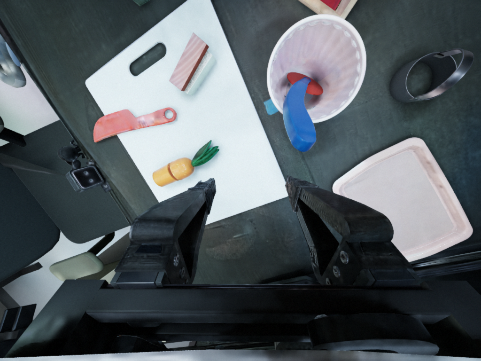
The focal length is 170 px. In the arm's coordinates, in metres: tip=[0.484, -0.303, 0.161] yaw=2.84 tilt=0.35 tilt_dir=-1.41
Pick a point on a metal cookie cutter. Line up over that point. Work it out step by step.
Metal cookie cutter: at (444, 70)
Where the gripper would land: (260, 150)
Offset right in the picture: about 0.244 m
Offset up in the picture: about 0.114 m
Picture right, in the arm's axes = (cos(yaw), sin(yaw)) = (cos(2.84), sin(2.84)) = (-0.955, 0.297)
Picture up, in the arm's axes = (-sin(yaw), cos(yaw)) = (-0.297, -0.955)
Move = offset right * picture right + offset up * picture up = 0.244 * (-0.955, 0.297) + 0.114 * (-0.297, -0.955) = (-0.267, -0.036) m
Goal = tip + move = (0.484, -0.303) + (-0.267, -0.036) = (0.217, -0.339) m
Length of the move = sqrt((-0.267)^2 + (-0.036)^2) = 0.269 m
Lined up before moving (within 0.02 m)? 0.269 >= 0.02, so no
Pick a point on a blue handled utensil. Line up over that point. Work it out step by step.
Blue handled utensil: at (301, 124)
Where the gripper would land: (260, 150)
Offset right in the picture: about 0.046 m
Offset up in the picture: about 0.046 m
Picture right, in the arm's axes = (cos(yaw), sin(yaw)) = (cos(2.84), sin(2.84)) = (-0.955, 0.297)
Picture up, in the arm's axes = (-sin(yaw), cos(yaw)) = (-0.297, -0.955)
Move = offset right * picture right + offset up * picture up = 0.046 * (-0.955, 0.297) + 0.046 * (-0.297, -0.955) = (-0.058, -0.030) m
Goal = tip + move = (0.484, -0.303) + (-0.058, -0.030) = (0.426, -0.333) m
Length of the move = sqrt((-0.058)^2 + (-0.030)^2) = 0.065 m
Lined up before moving (within 0.02 m)? 0.065 >= 0.02, so no
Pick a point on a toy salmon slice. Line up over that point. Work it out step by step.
Toy salmon slice: at (188, 58)
Where the gripper would land: (260, 150)
Offset right in the picture: about -0.112 m
Offset up in the picture: about 0.140 m
Picture right, in the arm's axes = (cos(yaw), sin(yaw)) = (cos(2.84), sin(2.84)) = (-0.955, 0.297)
Picture up, in the arm's axes = (-sin(yaw), cos(yaw)) = (-0.297, -0.955)
Move = offset right * picture right + offset up * picture up = -0.112 * (-0.955, 0.297) + 0.140 * (-0.297, -0.955) = (0.065, -0.167) m
Goal = tip + move = (0.484, -0.303) + (0.065, -0.167) = (0.549, -0.470) m
Length of the move = sqrt(0.065^2 + (-0.167)^2) = 0.179 m
Lined up before moving (within 0.02 m)? 0.179 >= 0.02, so no
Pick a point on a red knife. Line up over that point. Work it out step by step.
Red knife: at (102, 125)
Where the gripper would land: (260, 150)
Offset right in the picture: about -0.320 m
Offset up in the picture: about 0.045 m
Picture right, in the arm's axes = (cos(yaw), sin(yaw)) = (cos(2.84), sin(2.84)) = (-0.955, 0.297)
Picture up, in the arm's axes = (-sin(yaw), cos(yaw)) = (-0.297, -0.955)
Move = offset right * picture right + offset up * picture up = -0.320 * (-0.955, 0.297) + 0.045 * (-0.297, -0.955) = (0.292, -0.138) m
Goal = tip + move = (0.484, -0.303) + (0.292, -0.138) = (0.776, -0.441) m
Length of the move = sqrt(0.292^2 + (-0.138)^2) = 0.323 m
Lined up before moving (within 0.02 m)? 0.323 >= 0.02, so no
